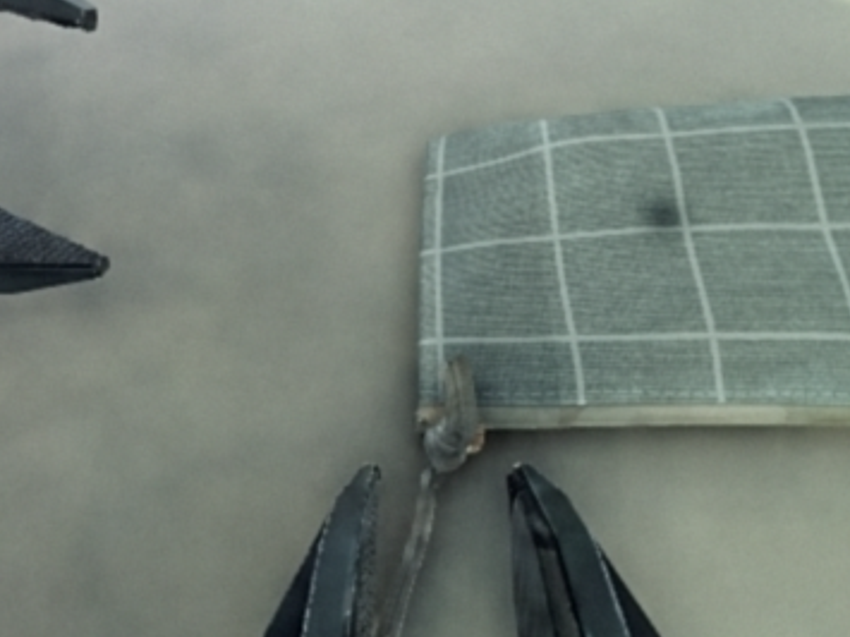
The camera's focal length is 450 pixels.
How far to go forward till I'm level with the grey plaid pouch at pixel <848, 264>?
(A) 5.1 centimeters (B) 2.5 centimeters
(A)
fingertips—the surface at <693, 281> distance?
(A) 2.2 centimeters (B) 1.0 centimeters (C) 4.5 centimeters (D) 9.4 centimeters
(D)
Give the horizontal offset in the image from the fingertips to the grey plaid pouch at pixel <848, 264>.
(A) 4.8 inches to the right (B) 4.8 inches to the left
(A)
